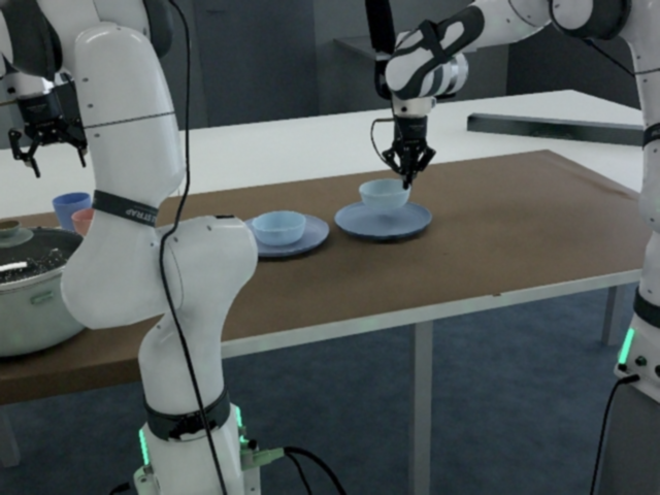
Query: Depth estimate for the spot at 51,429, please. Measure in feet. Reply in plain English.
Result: In this image, the depth of the spot at 51,429 is roughly 6.7 feet.
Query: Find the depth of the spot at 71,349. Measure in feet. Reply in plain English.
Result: From where the picture was taken, the spot at 71,349 is about 3.6 feet away.
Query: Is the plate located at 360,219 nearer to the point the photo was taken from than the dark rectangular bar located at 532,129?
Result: Yes
